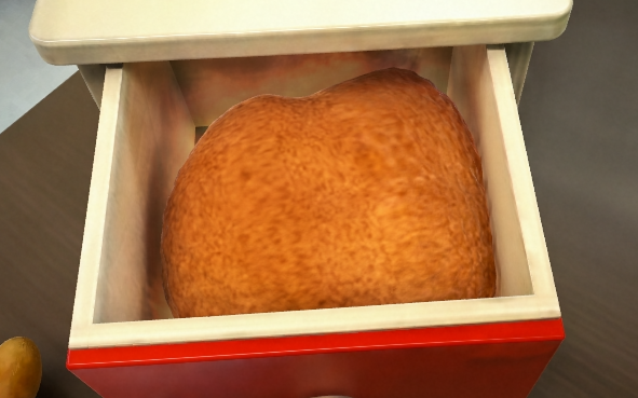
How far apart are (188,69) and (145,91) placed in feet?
0.14

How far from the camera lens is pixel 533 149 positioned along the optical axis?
11.63 inches

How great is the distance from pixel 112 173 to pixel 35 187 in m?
0.13

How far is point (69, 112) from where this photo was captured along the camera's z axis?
32.4 centimetres

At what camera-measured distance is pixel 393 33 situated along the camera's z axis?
7.49 inches

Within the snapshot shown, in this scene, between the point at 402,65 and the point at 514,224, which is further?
the point at 402,65

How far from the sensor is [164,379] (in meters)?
0.17

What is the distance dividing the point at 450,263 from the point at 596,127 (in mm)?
142

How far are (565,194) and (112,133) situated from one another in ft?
0.59

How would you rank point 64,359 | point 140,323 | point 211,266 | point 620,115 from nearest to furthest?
1. point 140,323
2. point 211,266
3. point 64,359
4. point 620,115

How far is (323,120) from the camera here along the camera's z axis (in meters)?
0.21

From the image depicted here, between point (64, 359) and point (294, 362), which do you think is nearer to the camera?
point (294, 362)

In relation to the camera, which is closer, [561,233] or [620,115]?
[561,233]

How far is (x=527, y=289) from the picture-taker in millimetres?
169

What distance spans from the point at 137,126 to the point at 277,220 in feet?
0.18

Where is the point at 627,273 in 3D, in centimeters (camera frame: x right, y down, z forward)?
(11.4, 2.7, 26.2)

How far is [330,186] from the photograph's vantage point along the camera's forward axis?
0.20 metres

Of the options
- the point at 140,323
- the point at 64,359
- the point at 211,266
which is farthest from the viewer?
the point at 64,359

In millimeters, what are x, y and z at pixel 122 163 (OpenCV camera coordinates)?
(-54, -10, 196)

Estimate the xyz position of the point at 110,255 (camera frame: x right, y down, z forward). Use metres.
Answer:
(-0.053, 0.014, 0.182)

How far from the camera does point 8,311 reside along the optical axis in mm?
272

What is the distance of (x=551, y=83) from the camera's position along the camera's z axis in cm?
31.4

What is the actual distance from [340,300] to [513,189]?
0.175 ft
